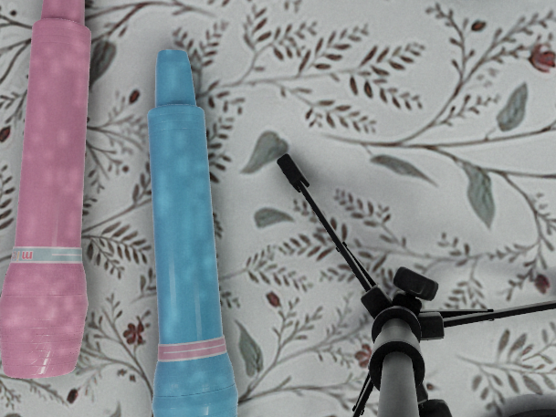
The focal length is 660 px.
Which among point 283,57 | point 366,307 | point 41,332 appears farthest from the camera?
point 283,57

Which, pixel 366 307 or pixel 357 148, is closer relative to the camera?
pixel 366 307

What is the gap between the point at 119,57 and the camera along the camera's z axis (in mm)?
417

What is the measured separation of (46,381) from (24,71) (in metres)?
0.190

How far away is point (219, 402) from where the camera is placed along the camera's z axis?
0.358 m

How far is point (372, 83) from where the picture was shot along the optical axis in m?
0.389

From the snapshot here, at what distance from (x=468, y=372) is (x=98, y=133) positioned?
0.263m

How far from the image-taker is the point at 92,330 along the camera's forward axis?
1.351 ft

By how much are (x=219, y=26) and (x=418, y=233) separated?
6.89 inches

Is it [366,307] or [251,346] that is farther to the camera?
[251,346]

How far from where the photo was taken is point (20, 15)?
43.0 cm

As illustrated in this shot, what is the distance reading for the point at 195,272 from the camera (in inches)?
14.45

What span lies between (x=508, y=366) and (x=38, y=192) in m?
0.280

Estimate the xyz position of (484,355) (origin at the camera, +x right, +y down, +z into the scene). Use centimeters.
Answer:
(11.8, 8.4, 37.1)

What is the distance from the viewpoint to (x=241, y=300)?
1.303ft

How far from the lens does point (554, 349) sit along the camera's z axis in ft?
1.196

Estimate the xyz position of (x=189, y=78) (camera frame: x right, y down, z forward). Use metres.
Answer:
(-0.051, -0.076, 0.387)

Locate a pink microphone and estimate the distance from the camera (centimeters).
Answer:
[59,109], 38.7 centimeters
